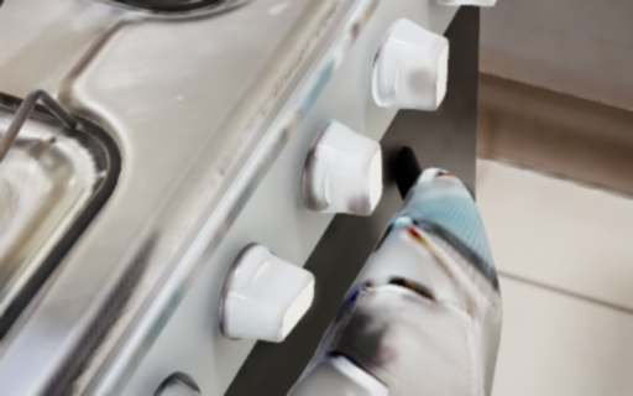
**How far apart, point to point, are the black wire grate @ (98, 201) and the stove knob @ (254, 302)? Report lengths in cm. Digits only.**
6.6

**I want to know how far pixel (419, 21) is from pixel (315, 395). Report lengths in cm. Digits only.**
16.9

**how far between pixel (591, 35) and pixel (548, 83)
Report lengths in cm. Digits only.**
7.6

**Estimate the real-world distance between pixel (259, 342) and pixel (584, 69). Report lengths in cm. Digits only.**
89.2

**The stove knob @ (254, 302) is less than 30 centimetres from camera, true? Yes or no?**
no

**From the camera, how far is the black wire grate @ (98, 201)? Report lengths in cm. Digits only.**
56.7

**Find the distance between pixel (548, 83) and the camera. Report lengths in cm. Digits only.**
153.8

